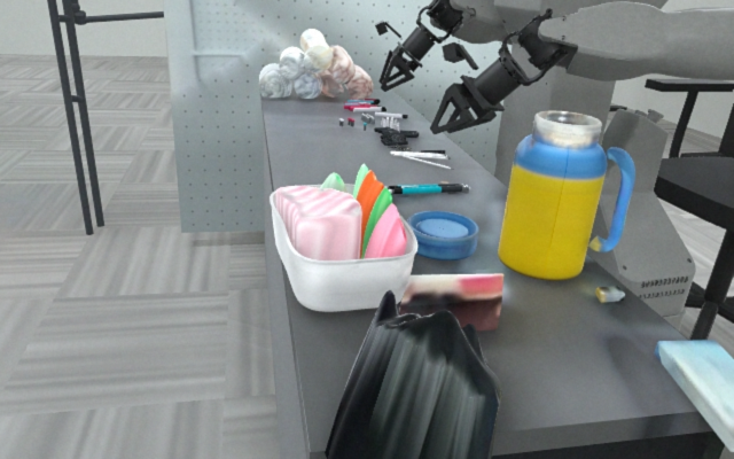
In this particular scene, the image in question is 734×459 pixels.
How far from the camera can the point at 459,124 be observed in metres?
0.932

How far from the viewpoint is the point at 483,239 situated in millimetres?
770

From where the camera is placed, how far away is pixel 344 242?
610 millimetres

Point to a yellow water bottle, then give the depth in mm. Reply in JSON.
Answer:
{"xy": [568, 184], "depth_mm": 620}

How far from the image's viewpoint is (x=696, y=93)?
5.503ft

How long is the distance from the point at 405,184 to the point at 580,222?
0.364 meters

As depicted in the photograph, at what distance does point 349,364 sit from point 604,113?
957mm

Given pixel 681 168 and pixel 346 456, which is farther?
pixel 681 168

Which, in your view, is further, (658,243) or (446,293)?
(658,243)

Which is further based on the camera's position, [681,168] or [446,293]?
[681,168]

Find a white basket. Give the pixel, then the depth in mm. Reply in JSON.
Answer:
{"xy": [361, 290], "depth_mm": 567}

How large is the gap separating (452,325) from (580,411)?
12.6cm

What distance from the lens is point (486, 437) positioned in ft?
1.334

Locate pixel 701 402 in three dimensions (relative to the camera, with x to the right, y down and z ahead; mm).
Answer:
(277, 143, 473)

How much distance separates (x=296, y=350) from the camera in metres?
0.522

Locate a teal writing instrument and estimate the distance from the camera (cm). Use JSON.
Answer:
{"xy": [401, 191], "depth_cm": 89.9}

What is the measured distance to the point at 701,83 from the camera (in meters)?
1.641

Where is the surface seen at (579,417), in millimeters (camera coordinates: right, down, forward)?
(172, 152, 463)

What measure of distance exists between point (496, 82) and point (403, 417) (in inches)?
25.89

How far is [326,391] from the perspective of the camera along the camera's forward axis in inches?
18.62
